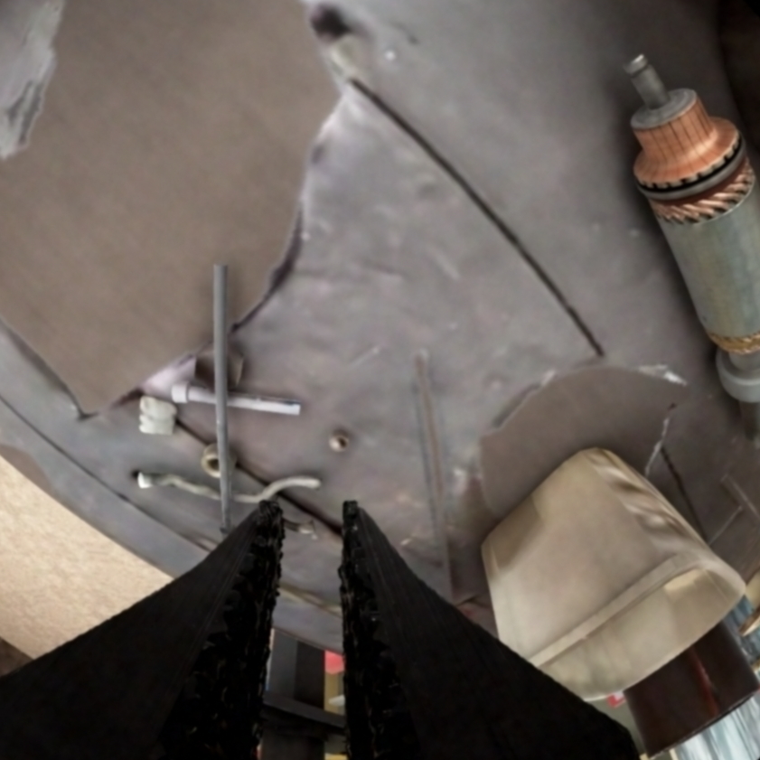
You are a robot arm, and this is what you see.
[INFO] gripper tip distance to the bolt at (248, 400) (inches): 2.8
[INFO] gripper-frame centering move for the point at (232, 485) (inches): left by 1.5, then down by 1.9
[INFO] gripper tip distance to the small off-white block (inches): 3.8
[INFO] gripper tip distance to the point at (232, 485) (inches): 3.8
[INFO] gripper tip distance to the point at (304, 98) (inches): 4.8
